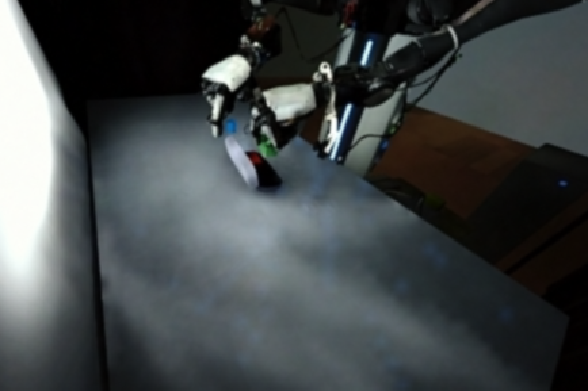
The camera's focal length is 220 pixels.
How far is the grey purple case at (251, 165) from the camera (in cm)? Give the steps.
True size ~ 17.4 cm
Edges: (227, 136), (273, 192)
Size in the image = sqrt((273 - 227)**2 + (192 - 136)**2) = 72 px
Depth = focal length * true size / size in the image = 220 * 17.4 / 72 = 53.2 cm
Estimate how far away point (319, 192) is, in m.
0.537
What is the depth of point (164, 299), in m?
0.306
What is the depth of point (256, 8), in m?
0.600
